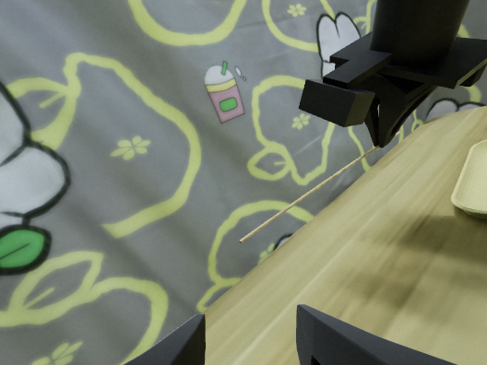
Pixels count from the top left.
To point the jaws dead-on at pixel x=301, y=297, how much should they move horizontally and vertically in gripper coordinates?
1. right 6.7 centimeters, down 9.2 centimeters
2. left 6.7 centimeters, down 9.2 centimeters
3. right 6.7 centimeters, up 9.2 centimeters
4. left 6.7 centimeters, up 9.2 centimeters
1

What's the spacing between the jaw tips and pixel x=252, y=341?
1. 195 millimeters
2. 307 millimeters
1

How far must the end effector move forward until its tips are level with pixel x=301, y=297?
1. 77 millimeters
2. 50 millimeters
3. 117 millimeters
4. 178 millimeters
4

